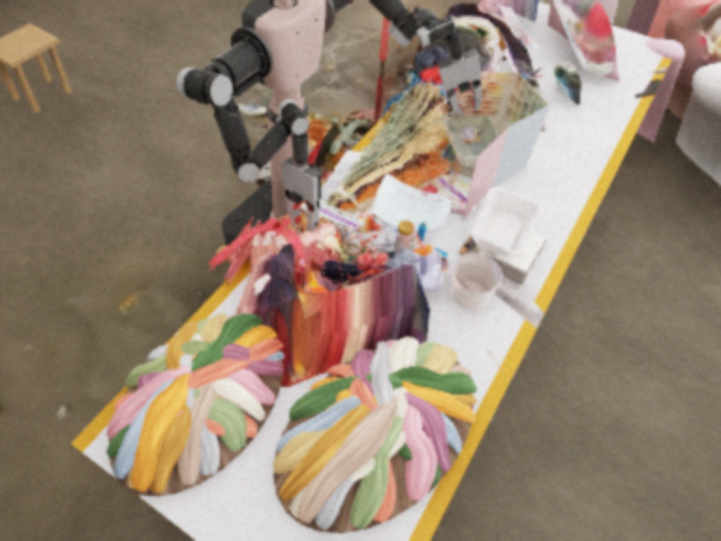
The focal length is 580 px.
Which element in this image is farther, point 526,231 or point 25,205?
point 25,205

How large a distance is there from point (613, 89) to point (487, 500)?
201.9cm

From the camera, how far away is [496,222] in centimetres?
220.7

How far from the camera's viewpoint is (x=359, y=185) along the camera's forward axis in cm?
230.7

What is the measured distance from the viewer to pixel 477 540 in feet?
7.102

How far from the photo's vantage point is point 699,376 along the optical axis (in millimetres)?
2664

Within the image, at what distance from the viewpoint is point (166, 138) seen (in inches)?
132.70

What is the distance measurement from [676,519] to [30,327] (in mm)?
2776

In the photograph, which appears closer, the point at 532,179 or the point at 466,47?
the point at 532,179

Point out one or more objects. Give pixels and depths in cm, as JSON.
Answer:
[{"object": "white plastic tray", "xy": [492, 224], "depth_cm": 220.0}, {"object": "light green threads", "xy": [404, 132], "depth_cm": 254.6}]

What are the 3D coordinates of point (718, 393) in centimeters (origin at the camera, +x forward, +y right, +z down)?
(261.9, 154.5, 53.3)

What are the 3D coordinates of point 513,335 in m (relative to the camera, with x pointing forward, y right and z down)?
(1.999, 0.514, 0.219)

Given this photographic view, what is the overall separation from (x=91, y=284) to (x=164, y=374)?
1305 mm

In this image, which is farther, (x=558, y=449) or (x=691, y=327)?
(x=691, y=327)

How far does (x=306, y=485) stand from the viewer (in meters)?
1.543

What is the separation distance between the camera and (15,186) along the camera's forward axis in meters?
3.052

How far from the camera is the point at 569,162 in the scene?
2.558 metres

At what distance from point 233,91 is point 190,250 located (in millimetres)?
1230
